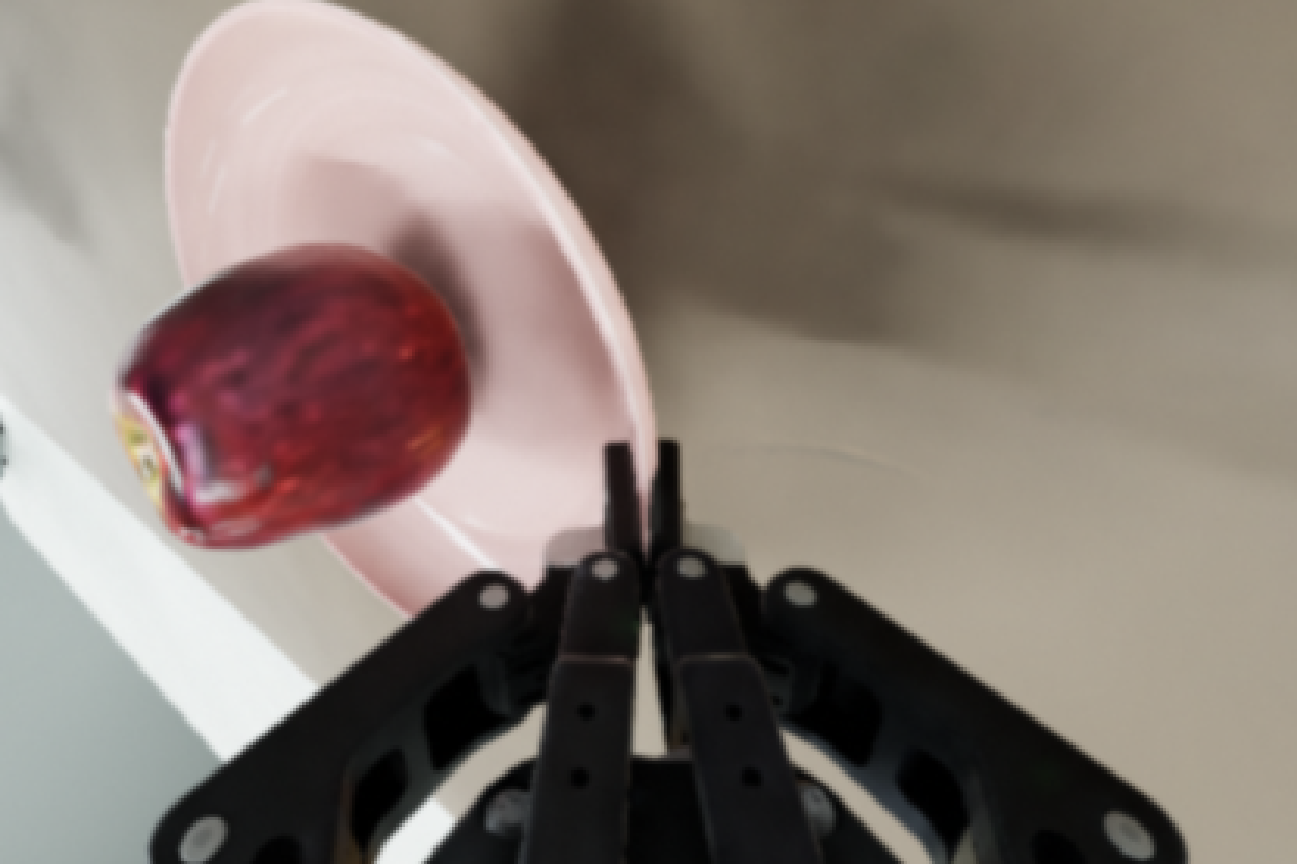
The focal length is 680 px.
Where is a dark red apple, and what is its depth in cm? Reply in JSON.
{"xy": [338, 338], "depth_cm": 15.5}
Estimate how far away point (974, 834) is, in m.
0.09
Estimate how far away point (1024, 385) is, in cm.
16.7
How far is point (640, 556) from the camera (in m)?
0.13
